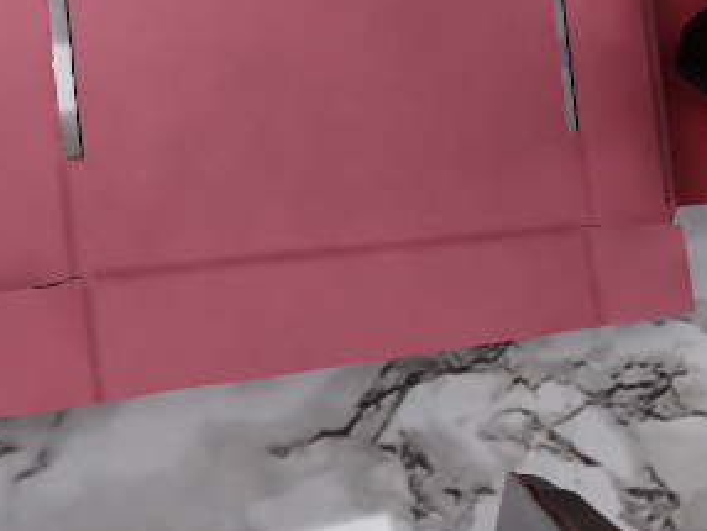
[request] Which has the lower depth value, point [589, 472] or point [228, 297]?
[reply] point [228, 297]
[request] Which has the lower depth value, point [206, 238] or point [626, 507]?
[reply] point [206, 238]
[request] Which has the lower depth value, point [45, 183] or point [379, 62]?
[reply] point [45, 183]
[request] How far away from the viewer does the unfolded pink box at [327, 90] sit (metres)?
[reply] around 0.295 m
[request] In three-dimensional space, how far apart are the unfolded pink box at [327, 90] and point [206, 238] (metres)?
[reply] around 0.042 m
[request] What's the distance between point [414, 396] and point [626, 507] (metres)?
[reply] around 0.064 m
